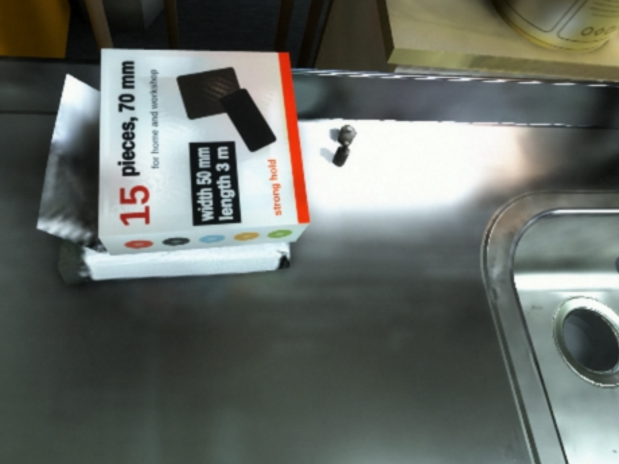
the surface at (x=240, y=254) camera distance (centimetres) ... 40.0
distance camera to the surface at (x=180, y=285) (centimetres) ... 40.1
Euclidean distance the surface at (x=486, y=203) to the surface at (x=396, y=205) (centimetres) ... 10.2
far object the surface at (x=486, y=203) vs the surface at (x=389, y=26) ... surface at (x=389, y=26)
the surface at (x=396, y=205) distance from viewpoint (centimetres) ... 48.0
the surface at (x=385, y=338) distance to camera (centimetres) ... 41.9
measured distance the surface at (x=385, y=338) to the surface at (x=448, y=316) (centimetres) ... 6.8
